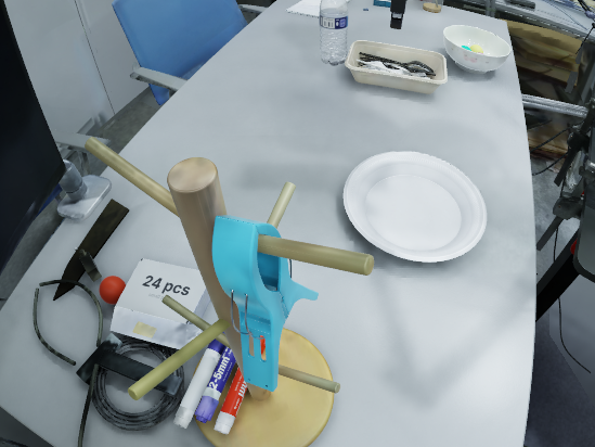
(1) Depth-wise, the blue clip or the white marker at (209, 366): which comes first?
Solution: the blue clip
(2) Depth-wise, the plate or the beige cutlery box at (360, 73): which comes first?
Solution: the plate
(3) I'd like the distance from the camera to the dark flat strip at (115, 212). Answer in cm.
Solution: 63.6 centimeters
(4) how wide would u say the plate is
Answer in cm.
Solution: 22.2 centimeters
